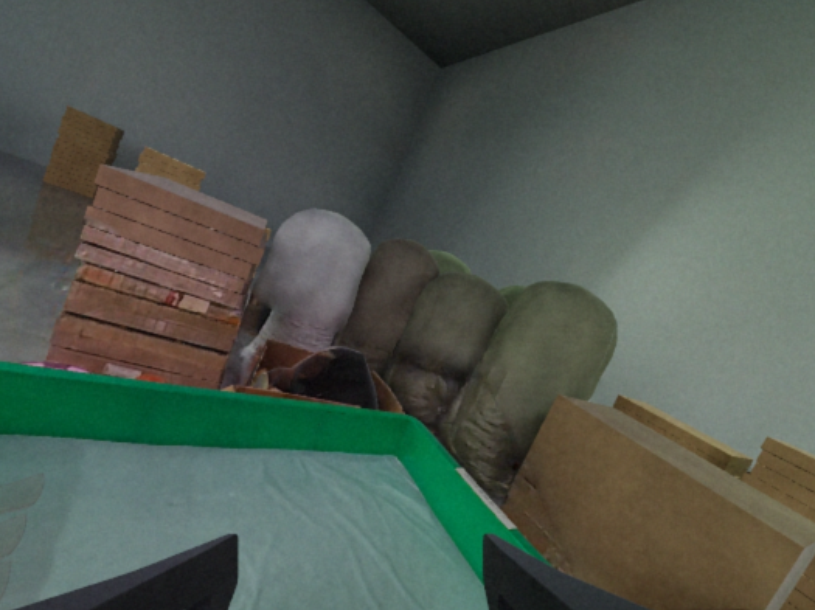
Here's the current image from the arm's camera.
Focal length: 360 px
how much do i slide the jaws over and up or down so they're lined up on the spot at (474, 564)
In centimetres, please. Round it. Just the number. Count left and down as positive.

-10, 25

How much farther forward along the gripper's axis is the spot at (283, 593) than the fingertips, in centimetres? Round it. Just the number.

21

How far past the fingertips, in the pointing direction, is the spot at (474, 564), in centimetres? Round it. Just the number.

34

